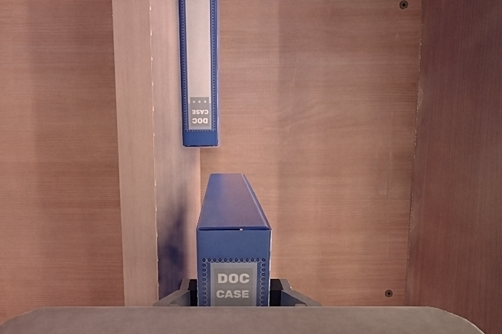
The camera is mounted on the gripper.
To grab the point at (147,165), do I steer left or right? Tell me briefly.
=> Confirmed: left.
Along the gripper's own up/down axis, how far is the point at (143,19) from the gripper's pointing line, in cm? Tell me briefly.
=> Just 16.5 centimetres up.
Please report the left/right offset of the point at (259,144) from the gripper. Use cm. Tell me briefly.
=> Should be 5.9 centimetres to the right.
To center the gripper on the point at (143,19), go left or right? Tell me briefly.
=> Pretty sure it's left.
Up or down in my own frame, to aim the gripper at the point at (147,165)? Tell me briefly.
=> Move up.
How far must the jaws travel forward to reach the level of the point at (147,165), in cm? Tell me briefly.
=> 2.6 centimetres forward.
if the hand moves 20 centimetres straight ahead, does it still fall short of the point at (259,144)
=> yes
